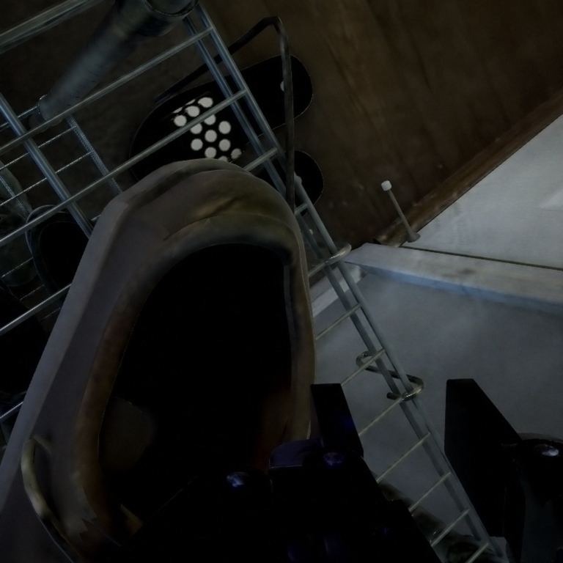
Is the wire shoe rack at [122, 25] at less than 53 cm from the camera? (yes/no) yes
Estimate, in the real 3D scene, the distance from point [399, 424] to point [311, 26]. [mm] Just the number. 595
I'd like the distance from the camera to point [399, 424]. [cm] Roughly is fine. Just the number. 62
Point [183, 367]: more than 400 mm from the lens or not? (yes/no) no
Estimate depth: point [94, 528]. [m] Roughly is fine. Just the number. 0.19
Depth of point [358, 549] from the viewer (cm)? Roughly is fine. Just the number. 9
